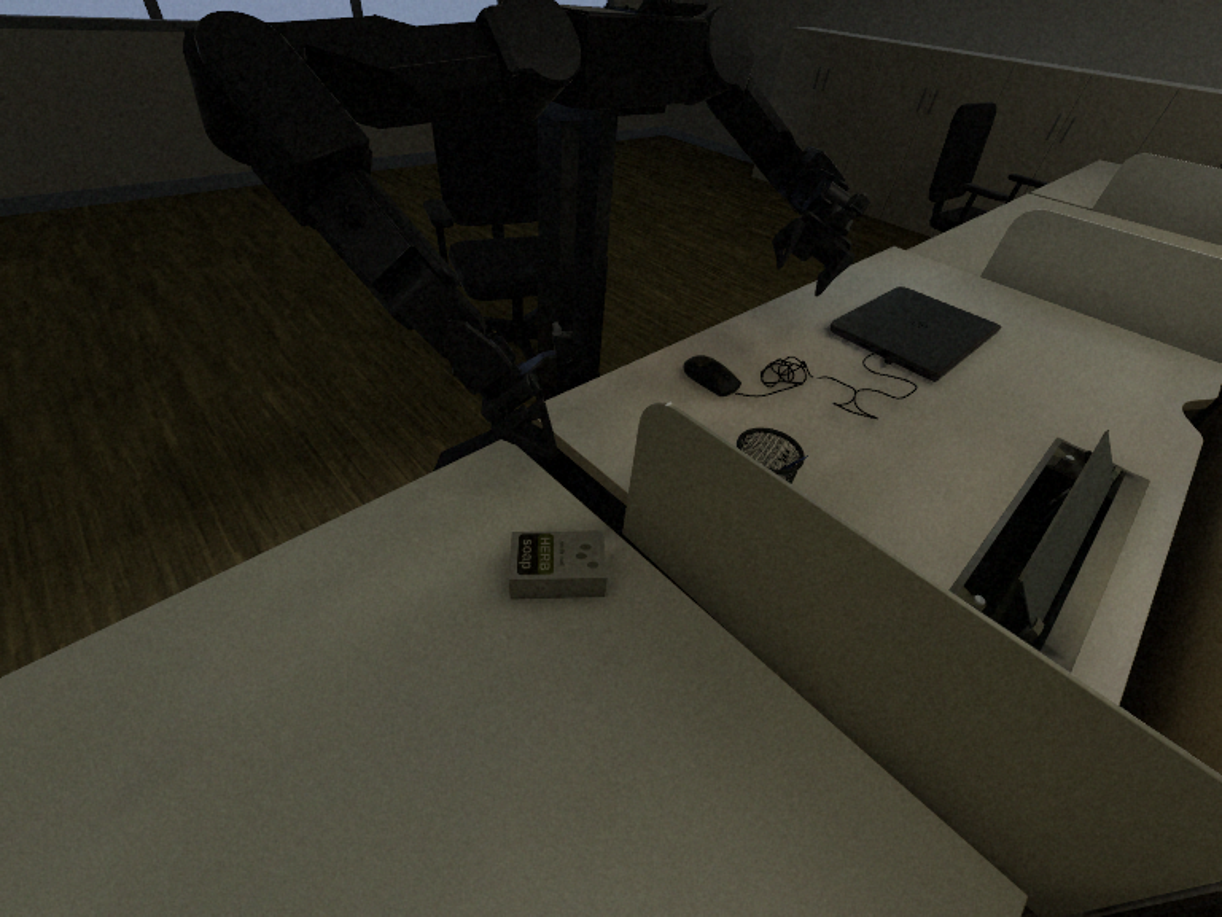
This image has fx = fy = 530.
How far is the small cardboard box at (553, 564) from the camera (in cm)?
63.4
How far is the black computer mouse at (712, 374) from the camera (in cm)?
95.2
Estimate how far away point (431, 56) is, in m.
0.625
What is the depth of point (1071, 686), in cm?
37.9
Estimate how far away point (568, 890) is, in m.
0.447
